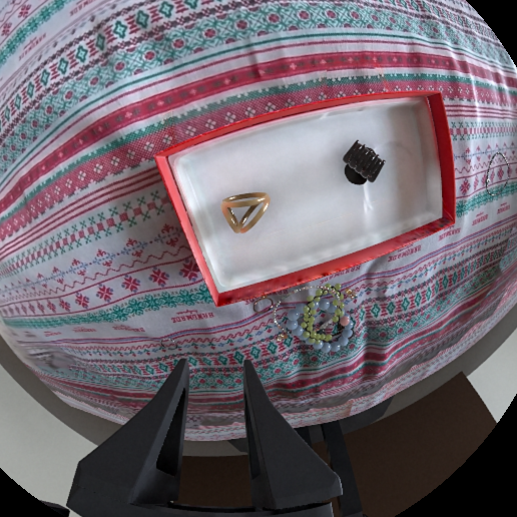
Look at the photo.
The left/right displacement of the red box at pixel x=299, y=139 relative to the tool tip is 0.048 meters to the right.
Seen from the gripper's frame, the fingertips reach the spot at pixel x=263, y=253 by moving 0.029 meters to the right, 0.033 meters up and 0.062 meters forward.
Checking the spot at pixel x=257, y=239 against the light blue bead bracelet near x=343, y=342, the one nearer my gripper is the spot at pixel x=257, y=239.
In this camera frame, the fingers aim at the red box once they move up.
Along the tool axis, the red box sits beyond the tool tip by 0.066 meters.
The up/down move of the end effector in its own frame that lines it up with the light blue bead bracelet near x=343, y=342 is 0.081 meters down.
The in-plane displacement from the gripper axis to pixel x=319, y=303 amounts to 0.091 meters to the right and 0.034 meters down.
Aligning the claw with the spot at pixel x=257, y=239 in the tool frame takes 0.025 meters to the right and 0.042 meters up.
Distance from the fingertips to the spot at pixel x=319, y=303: 0.128 meters.
